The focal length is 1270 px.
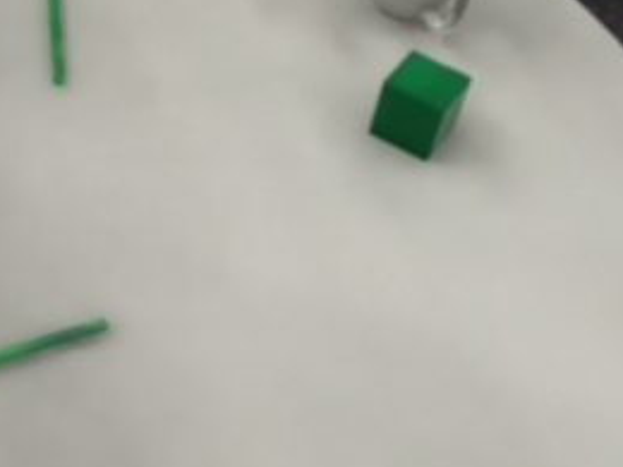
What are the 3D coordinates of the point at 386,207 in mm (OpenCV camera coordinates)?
(52, -18, 896)

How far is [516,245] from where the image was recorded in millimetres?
893

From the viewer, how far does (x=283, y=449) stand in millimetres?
736

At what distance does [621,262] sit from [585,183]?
7.9 centimetres

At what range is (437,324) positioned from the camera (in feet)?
2.71

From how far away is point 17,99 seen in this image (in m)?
0.90

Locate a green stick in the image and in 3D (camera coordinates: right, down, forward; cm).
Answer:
[49, 341], at (-15.6, 6.4, 74.8)

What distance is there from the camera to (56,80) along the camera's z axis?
3.031ft

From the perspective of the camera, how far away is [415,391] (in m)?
0.79

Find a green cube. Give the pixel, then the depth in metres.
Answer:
(420, 92), 0.912 metres

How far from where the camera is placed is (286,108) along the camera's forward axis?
950mm

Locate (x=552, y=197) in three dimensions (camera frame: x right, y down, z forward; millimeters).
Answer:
(172, -26, 935)

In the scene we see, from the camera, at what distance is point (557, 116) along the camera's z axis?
1.00 m

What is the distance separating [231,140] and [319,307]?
0.534ft
